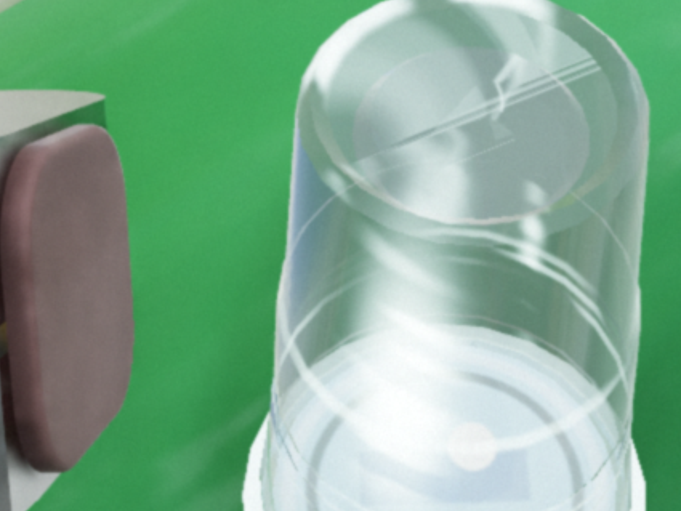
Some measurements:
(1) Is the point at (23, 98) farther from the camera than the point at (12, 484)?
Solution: yep
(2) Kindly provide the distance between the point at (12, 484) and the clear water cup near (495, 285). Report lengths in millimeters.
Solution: approx. 50 mm
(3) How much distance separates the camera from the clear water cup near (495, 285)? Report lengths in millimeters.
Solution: approx. 135 mm
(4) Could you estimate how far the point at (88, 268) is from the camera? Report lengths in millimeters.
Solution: approx. 130 mm
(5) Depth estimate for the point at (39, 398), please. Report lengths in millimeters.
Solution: approx. 116 mm
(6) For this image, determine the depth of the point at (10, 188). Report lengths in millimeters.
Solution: approx. 115 mm
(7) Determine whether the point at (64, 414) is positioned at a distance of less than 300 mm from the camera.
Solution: yep
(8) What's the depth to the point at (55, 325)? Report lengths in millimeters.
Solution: approx. 120 mm
